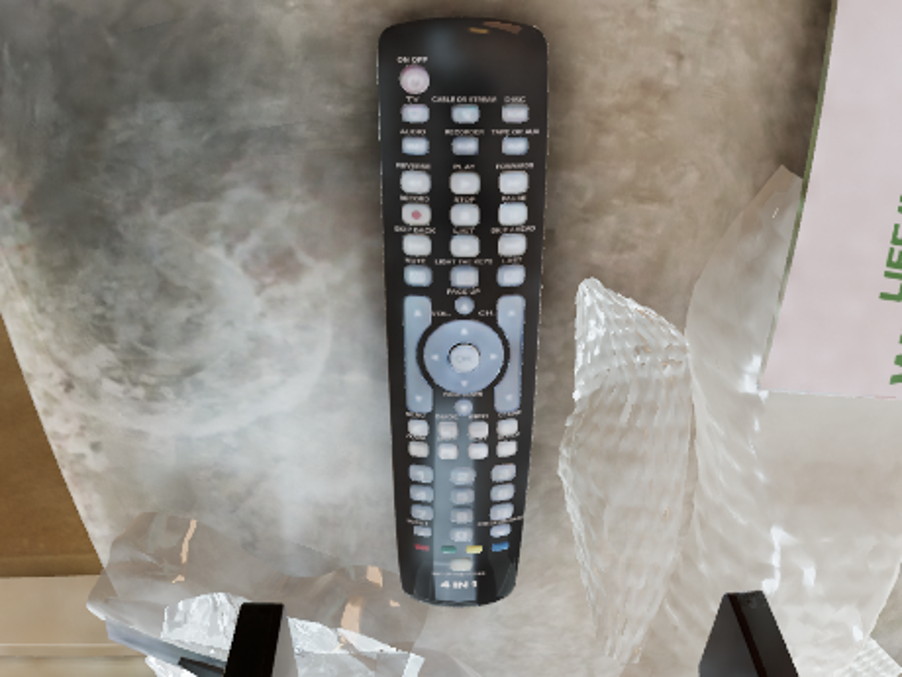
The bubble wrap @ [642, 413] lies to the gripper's right.
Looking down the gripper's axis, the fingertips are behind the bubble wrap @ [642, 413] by 12.1 centimeters.
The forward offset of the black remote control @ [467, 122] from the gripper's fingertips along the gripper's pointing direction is 13.0 centimeters.
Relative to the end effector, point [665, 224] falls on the right.
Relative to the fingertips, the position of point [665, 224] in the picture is higher.
